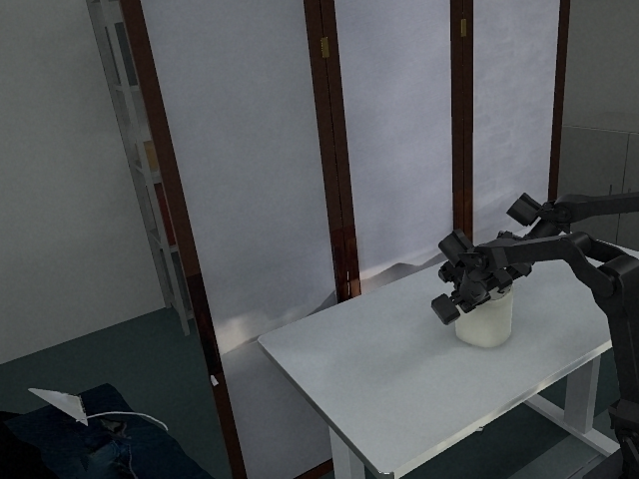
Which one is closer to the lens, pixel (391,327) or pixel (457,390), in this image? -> Pixel (457,390) is closer to the camera.
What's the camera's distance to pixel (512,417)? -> Close to 2.1 m.
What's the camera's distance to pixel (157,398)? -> It's roughly 2.4 m from the lens.
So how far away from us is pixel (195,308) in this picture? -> Approximately 1.4 m.
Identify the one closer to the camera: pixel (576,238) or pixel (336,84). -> Pixel (576,238) is in front.
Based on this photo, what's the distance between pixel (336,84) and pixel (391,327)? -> It's about 0.7 m.
